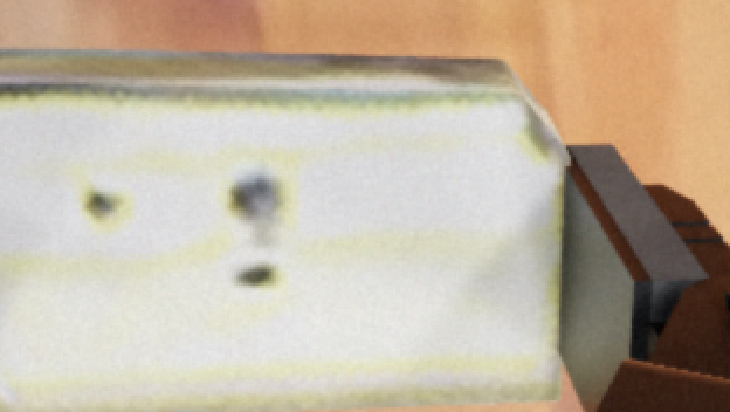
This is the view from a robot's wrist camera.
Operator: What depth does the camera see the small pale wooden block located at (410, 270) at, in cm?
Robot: It's 14.7 cm away.
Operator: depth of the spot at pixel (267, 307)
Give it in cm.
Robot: 14.7 cm or so.
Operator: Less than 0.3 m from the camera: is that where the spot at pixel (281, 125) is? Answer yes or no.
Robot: yes
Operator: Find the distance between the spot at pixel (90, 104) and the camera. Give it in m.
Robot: It's roughly 0.136 m from the lens.
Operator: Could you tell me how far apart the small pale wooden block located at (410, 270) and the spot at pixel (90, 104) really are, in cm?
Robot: Close to 3.9 cm.
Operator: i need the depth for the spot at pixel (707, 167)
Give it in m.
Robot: Its depth is about 0.227 m.
